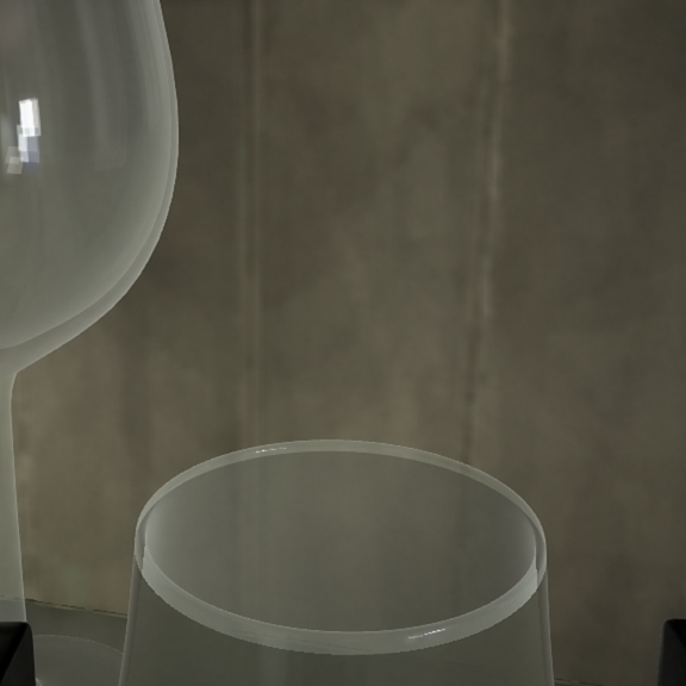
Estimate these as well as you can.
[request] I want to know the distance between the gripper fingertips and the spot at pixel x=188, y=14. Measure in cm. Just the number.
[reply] 18.2
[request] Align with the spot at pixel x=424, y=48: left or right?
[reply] right
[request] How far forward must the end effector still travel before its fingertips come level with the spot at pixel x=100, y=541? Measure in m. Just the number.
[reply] 0.170
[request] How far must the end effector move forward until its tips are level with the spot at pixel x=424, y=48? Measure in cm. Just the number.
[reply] 13.9
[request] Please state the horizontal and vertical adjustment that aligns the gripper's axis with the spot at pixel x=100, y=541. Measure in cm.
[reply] left 6.7, down 6.7
